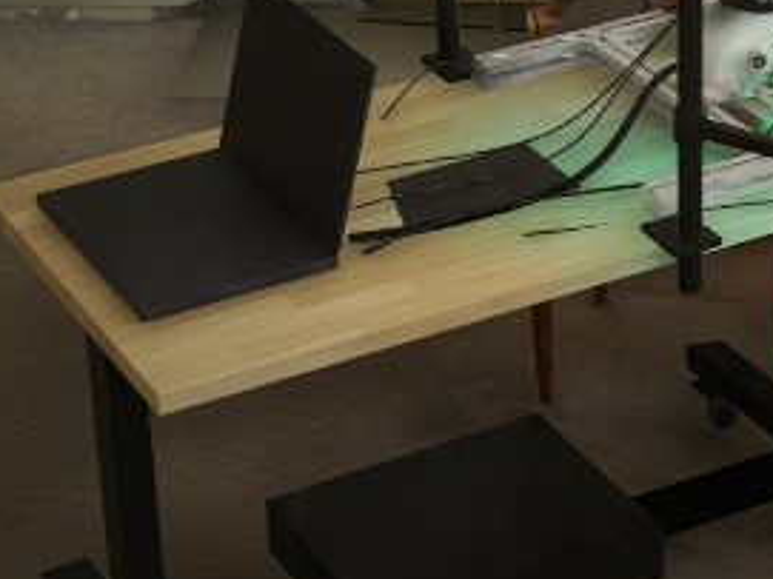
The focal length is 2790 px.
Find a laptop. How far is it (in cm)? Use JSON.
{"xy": [235, 218], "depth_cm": 352.9}
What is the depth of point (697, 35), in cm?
337.6
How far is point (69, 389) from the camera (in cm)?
459.1
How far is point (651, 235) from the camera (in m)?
3.516
